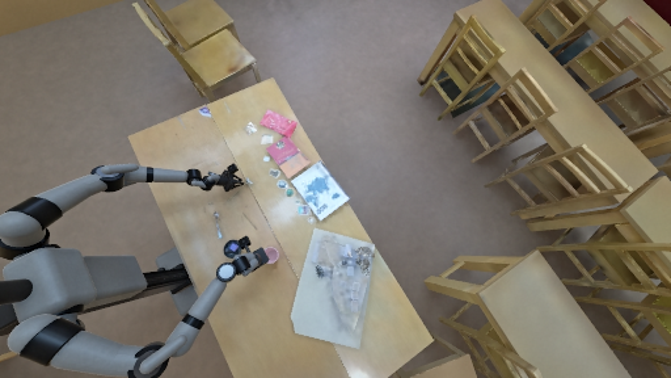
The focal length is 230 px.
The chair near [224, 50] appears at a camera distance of 1.86 m.
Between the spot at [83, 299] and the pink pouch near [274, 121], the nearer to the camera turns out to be the spot at [83, 299].
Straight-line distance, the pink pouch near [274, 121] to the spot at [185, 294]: 1.34 m.
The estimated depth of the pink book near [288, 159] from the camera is 1.34 m.
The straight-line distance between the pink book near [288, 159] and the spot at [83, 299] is 0.95 m.
